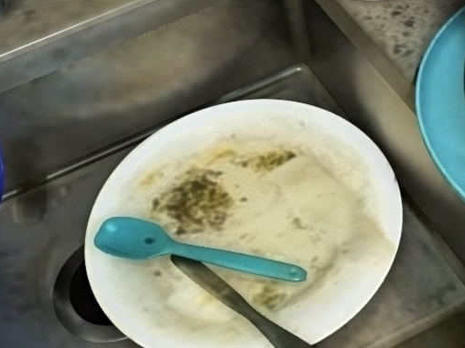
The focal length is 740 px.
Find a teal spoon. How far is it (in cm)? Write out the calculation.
Position in the image: (141, 234)
Edges: (98, 231), (306, 273)
Span in the image = √((306 − 98)² + (273 − 231)²) = 212 px
Physical span ≈ 18.7 cm
Depth = focal length × physical span ÷ span in the image = 740 × 18.7 ÷ 212 = 65.3 cm
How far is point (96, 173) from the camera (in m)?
0.720
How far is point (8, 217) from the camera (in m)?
0.700
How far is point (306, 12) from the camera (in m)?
0.690
